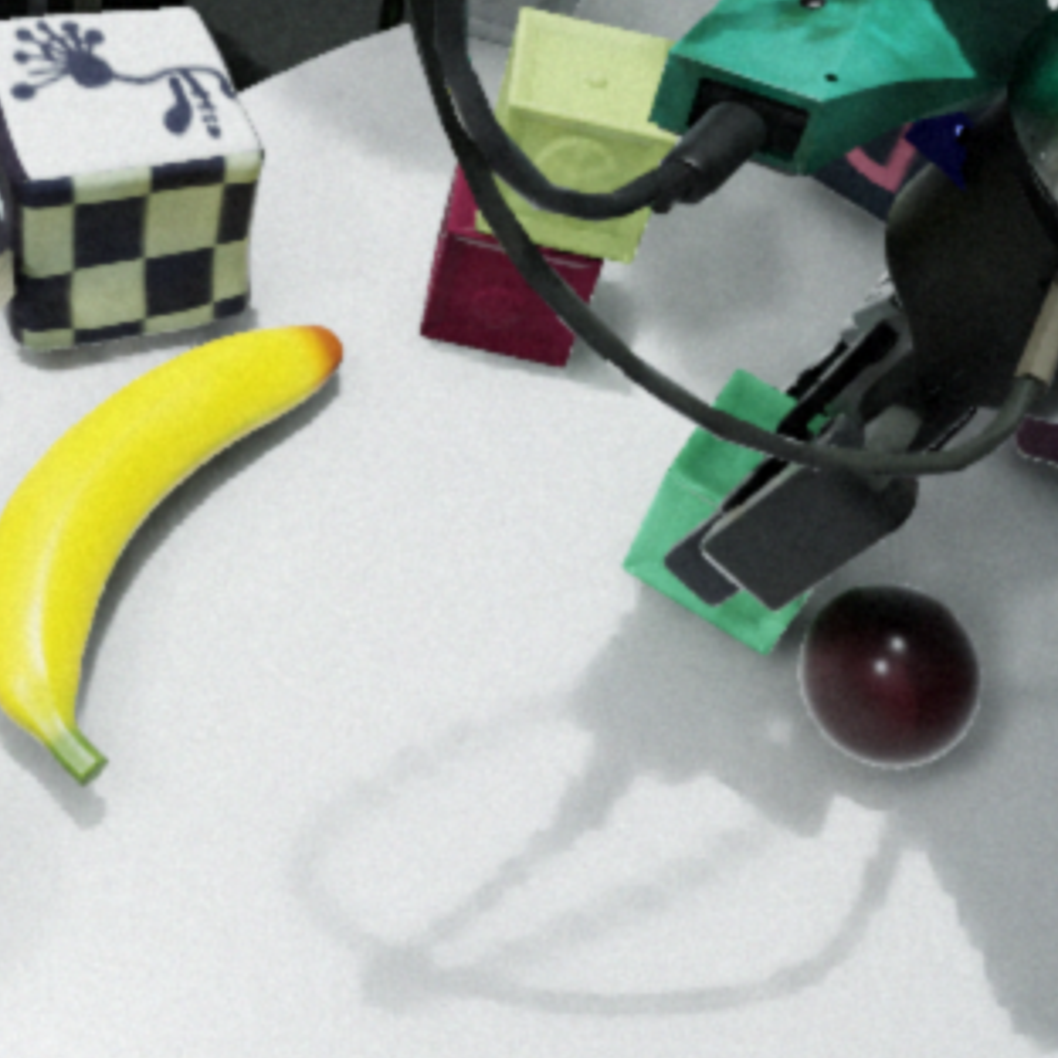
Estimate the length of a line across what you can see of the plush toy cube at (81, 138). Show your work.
True size: about 10.9 cm
Endpoints: (74, 13), (94, 345)
Apparent size = sqrt((94 - 74)^2 + (345 - 13)^2) = 333 px
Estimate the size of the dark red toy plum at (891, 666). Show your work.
True size: about 5.2 cm
Endpoints: (891, 583), (891, 765)
Apparent size = 765 - 583 = 182 px
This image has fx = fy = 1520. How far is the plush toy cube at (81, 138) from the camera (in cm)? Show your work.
Distance from the camera = focal length * true size / apparent size = 1520 * 10.9 / 333 = 49.8 cm
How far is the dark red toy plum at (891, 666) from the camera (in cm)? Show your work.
Distance from the camera = focal length * true size / apparent size = 1520 * 5.2 / 182 = 43.4 cm
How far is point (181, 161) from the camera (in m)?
0.47
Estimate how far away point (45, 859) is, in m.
0.40
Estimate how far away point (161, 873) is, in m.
0.40
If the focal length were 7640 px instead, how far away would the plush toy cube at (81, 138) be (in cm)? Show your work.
Distance from the camera = focal length * true size / apparent size = 7640 * 10.9 / 333 = 250.1 cm
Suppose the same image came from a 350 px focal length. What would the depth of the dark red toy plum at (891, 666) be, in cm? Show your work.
Distance from the camera = focal length * true size / apparent size = 350 * 5.2 / 182 = 10.0 cm
